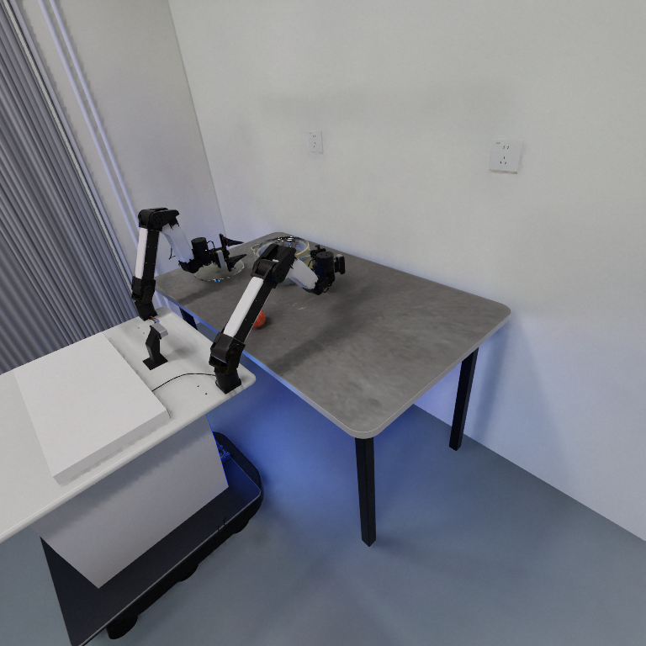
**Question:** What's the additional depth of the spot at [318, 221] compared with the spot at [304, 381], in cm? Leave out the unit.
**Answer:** 78

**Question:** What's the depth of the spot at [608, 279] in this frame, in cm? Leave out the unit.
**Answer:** 105

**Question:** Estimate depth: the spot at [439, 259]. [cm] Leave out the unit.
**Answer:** 143

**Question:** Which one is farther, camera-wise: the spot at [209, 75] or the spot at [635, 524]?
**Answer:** spot at [209, 75]

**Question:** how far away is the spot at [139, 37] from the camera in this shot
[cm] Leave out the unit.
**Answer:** 195

